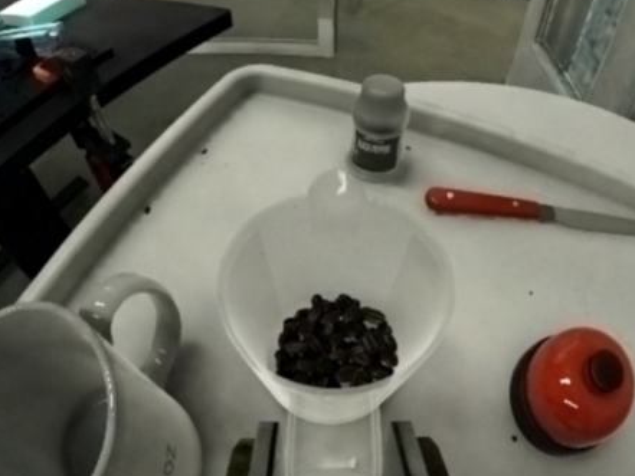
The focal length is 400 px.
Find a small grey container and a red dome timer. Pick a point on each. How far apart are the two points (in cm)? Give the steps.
Small grey container: at (376, 111), depth ≈ 24.2 cm
Red dome timer: at (593, 401), depth ≈ 14.5 cm
Gap across the image ≈ 18.1 cm
Depth gap = 24.2 - 14.5 = 9.7 cm
Distance = √(gap across the image² + depth gap²) = √(18.1² + 9.7²) = 20.5 cm
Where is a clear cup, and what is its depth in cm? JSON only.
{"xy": [370, 246], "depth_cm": 17.6}
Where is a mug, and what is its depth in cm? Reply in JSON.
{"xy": [7, 388], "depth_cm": 12.6}
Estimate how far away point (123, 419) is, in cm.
9.9
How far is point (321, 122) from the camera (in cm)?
32.8
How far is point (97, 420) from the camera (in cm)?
17.2
